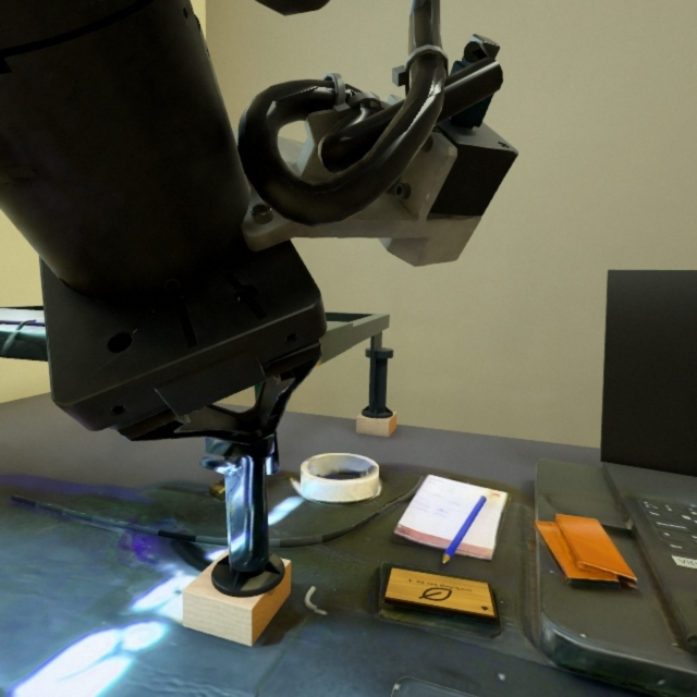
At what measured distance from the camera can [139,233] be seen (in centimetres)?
10.3

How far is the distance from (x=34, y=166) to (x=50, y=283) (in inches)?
1.78

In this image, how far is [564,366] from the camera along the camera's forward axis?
1142mm

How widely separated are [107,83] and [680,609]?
38.1cm

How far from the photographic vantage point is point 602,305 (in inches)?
43.31

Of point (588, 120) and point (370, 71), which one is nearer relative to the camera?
point (588, 120)

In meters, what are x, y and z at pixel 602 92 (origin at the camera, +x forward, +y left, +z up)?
(1.051, -0.563, 0.567)

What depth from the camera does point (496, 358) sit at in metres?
1.19

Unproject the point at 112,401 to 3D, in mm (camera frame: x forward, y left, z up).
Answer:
(106, 53, -12)

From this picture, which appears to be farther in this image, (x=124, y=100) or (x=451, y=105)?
(x=451, y=105)

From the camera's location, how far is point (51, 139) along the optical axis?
0.274 feet

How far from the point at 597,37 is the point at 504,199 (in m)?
0.38

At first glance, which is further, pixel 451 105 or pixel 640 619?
pixel 640 619

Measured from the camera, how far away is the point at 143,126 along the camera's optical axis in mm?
89

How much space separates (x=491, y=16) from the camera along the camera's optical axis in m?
1.10

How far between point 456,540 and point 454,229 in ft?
1.07

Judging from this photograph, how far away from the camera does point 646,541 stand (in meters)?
0.37

